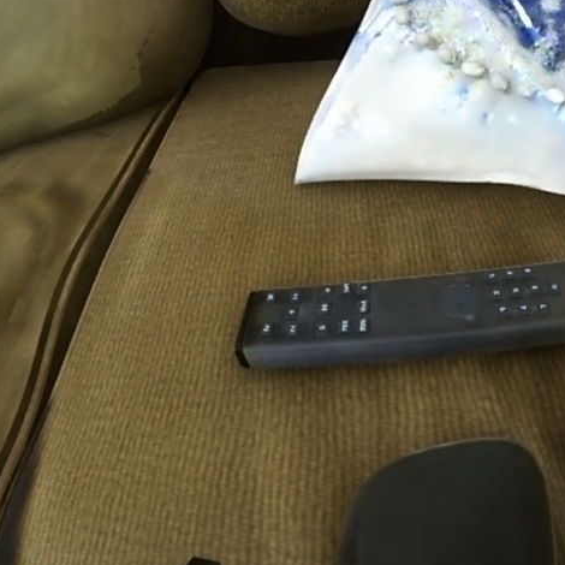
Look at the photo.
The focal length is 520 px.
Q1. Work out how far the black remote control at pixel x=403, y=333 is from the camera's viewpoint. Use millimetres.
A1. 232

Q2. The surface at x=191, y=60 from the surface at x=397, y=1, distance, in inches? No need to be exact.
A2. 12

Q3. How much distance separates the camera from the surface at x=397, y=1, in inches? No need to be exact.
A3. 11

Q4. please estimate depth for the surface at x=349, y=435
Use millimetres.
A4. 218

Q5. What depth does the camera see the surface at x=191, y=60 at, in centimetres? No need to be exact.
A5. 52

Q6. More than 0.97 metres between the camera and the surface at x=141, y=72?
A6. no

